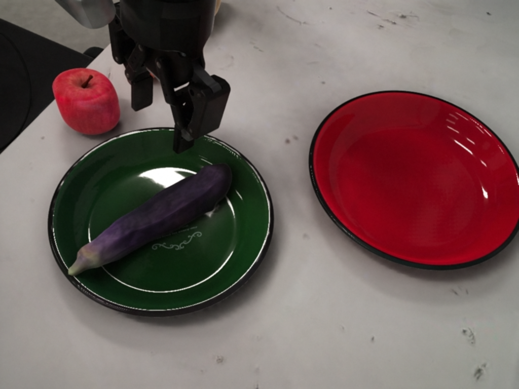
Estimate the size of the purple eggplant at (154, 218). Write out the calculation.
Physical span ~ 18.7 cm
Edges: (72, 265), (232, 174)
Span in the image = sqrt((232 - 72)**2 + (265 - 174)**2) = 184 px
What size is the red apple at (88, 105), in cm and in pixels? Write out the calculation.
Physical span ~ 7.6 cm
Edges: (76, 68), (98, 134)
Span in the image = sqrt((98 - 76)**2 + (134 - 68)**2) = 70 px
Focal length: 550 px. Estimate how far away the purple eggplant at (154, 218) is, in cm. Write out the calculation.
Depth = focal length * physical span / span in the image = 550 * 18.7 / 184 = 55.9 cm
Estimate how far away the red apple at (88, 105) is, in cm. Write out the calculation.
Depth = focal length * physical span / span in the image = 550 * 7.6 / 70 = 59.7 cm
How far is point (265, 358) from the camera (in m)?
0.517
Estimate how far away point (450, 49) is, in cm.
79.2
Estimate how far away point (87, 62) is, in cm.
118.4
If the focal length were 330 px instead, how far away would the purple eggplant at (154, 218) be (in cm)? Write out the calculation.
Depth = focal length * physical span / span in the image = 330 * 18.7 / 184 = 33.5 cm
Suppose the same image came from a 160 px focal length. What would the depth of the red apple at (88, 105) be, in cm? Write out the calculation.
Depth = focal length * physical span / span in the image = 160 * 7.6 / 70 = 17.4 cm
